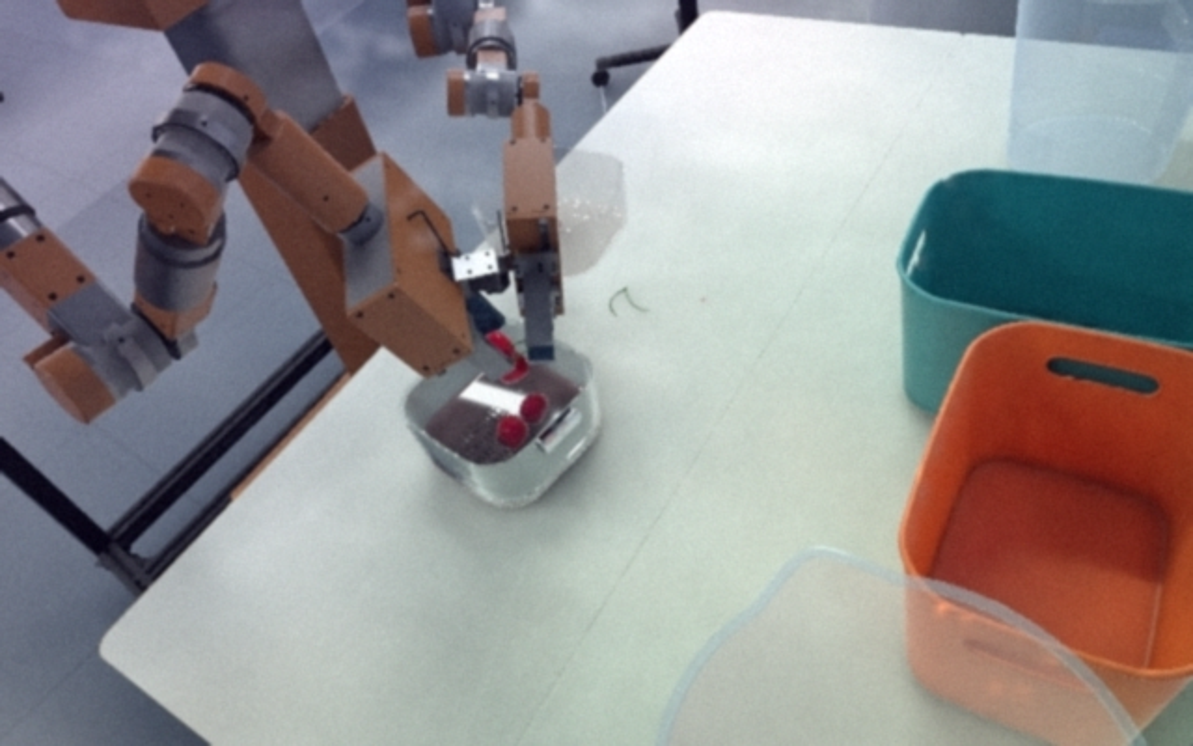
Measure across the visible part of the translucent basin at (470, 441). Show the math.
Physical size ≈ 16.2 cm
Edges: (427, 453), (598, 404)
Size in pixels = √((598 − 427)² + (453 − 404)²) = 178 px
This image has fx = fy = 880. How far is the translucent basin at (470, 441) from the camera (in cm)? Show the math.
Depth = focal length × physical size / size in pixels = 880 × 16.2 / 178 = 80.1 cm
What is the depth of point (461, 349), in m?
0.640
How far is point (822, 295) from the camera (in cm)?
90.7
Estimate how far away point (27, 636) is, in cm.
178.5
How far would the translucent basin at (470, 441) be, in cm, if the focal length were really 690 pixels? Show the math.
Depth = focal length × physical size / size in pixels = 690 × 16.2 / 178 = 62.8 cm
